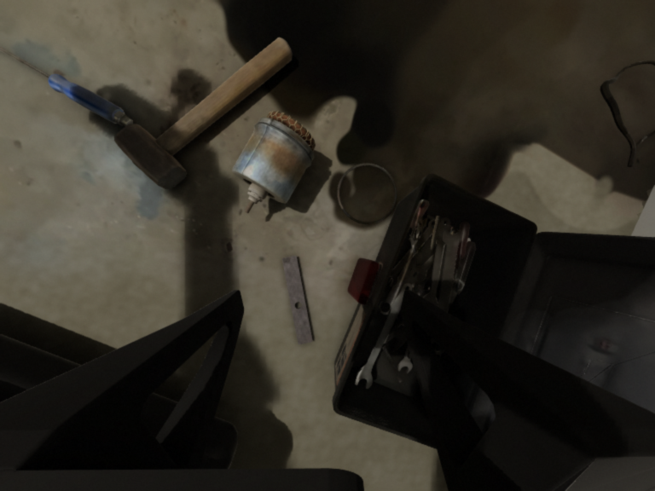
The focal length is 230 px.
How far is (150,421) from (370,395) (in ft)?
0.926

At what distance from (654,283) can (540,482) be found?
41.0 centimetres

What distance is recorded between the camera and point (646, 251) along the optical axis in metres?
0.262

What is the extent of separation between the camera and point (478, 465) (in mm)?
62

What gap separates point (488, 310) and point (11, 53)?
2.619ft

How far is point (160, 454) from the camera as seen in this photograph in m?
0.062

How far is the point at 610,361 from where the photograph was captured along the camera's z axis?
27.0 cm

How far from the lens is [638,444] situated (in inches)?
1.44

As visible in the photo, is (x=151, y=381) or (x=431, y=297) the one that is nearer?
(x=151, y=381)

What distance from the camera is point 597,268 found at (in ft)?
1.011

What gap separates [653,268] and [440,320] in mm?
400

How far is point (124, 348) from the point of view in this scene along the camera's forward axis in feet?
0.202

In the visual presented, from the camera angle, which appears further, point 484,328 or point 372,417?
point 484,328

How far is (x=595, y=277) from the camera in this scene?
30.6 centimetres

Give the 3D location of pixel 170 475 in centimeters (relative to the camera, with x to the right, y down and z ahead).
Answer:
(-2.3, 3.4, 3.3)

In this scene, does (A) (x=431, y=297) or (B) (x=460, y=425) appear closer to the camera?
(B) (x=460, y=425)

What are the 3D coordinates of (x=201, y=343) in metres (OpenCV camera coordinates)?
(-0.044, 0.034, 0.079)

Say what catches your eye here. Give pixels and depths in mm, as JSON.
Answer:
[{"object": "blue screwdriver", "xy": [88, 95], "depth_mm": 332}, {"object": "rusty metal cylinder", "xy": [263, 170], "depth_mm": 292}, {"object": "hammer", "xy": [147, 157], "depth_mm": 324}, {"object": "grey metal bar", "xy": [301, 326], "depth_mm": 371}]
